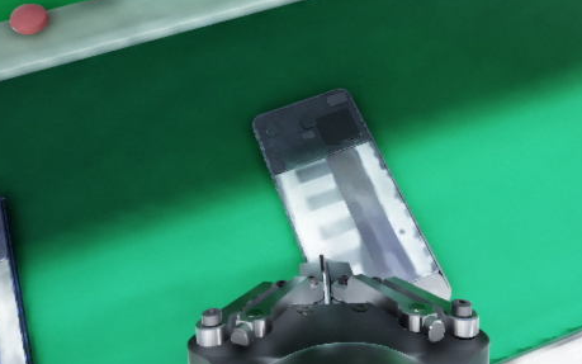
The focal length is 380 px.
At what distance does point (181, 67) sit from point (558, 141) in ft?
0.925

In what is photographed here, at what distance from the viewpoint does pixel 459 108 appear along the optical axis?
275 millimetres

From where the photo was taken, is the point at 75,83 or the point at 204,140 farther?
the point at 75,83

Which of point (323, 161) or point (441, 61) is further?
point (441, 61)

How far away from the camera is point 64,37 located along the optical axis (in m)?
0.308

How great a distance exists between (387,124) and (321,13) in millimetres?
117

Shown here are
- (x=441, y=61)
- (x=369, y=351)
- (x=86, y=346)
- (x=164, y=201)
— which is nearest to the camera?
(x=369, y=351)

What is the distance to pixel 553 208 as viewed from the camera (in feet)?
0.792

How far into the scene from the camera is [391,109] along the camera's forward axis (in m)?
0.277

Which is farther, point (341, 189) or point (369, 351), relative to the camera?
point (341, 189)

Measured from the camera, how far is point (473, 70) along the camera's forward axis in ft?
0.942

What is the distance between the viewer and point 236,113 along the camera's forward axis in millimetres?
282

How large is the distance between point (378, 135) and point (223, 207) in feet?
0.391

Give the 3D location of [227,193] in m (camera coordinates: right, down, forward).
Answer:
(-0.042, 0.008, 0.258)

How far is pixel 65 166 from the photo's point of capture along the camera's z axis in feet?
0.893

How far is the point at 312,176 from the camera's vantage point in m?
0.255

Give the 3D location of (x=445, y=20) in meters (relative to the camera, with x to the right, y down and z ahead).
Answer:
(0.127, -0.131, 0.307)

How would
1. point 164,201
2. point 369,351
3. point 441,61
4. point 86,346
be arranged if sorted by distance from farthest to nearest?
1. point 441,61
2. point 164,201
3. point 86,346
4. point 369,351

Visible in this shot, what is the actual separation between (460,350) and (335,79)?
224 millimetres

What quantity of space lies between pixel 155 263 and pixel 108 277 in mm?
29

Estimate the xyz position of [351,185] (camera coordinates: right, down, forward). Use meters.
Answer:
(0.041, 0.003, 0.251)

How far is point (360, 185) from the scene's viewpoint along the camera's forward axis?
0.821ft

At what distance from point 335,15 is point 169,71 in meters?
0.141
